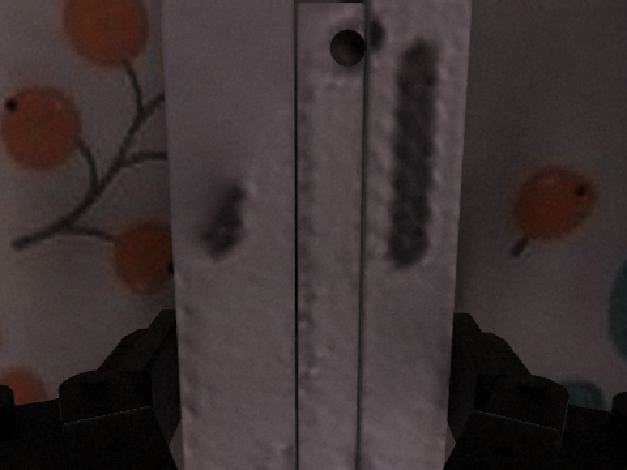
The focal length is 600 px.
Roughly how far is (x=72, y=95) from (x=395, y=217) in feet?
0.29

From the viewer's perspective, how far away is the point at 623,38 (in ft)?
0.50

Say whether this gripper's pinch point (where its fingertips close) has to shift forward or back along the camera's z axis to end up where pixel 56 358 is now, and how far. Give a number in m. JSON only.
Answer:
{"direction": "forward", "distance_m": 0.020}

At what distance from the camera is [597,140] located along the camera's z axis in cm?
15.7

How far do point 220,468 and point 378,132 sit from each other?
0.09 metres

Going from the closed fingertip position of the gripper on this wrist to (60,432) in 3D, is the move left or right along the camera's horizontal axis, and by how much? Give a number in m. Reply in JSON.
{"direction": "left", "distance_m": 0.043}

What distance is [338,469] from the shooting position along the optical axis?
142 mm

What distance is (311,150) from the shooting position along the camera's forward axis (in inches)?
4.95

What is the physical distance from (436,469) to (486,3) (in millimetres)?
114

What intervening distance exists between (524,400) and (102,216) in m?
0.12

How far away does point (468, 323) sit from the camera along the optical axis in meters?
0.14

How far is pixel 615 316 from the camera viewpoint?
0.550 ft

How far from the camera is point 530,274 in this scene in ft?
0.54

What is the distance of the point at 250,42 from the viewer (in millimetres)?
119

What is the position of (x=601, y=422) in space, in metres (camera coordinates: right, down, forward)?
(0.050, 0.033, 0.104)

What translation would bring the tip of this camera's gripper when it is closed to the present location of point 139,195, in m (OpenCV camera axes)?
(-0.047, -0.039, 0.010)

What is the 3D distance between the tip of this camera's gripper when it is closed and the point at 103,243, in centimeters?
6.4

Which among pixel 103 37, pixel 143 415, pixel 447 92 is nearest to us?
pixel 143 415

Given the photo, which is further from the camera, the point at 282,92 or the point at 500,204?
the point at 500,204

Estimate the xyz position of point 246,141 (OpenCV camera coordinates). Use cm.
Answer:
(-1.4, -1.9, 12.4)

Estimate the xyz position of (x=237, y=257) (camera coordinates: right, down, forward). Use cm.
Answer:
(-1.6, 0.5, 12.9)

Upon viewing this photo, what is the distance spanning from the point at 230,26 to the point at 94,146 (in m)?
0.06

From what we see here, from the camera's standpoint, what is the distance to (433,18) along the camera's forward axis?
0.386ft

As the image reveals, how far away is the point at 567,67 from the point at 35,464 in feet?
0.48

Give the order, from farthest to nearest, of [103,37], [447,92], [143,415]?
[103,37], [447,92], [143,415]

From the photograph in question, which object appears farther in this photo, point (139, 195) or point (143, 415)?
point (139, 195)

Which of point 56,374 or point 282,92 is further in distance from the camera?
point 56,374
